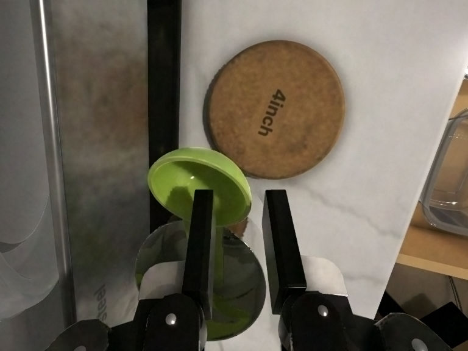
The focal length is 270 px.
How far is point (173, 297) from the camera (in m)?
0.066
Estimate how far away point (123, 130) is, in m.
0.125
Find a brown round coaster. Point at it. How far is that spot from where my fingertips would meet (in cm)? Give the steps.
Where the fingertips would meet: pixel (240, 205), depth ≈ 10.2 cm
Brown round coaster: pixel (281, 91), depth ≈ 18.9 cm
Forward = object depth − fingertip depth = 18.9 − 10.2 = 8.7 cm
Right of the fingertips ≈ 3.2 cm
Down from the fingertips ≈ -7.2 cm
Total distance = √(forward² + right² + down²) = √(8.7² + 3.2² + (-7.2)²) = 11.7 cm
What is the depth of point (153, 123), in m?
0.214
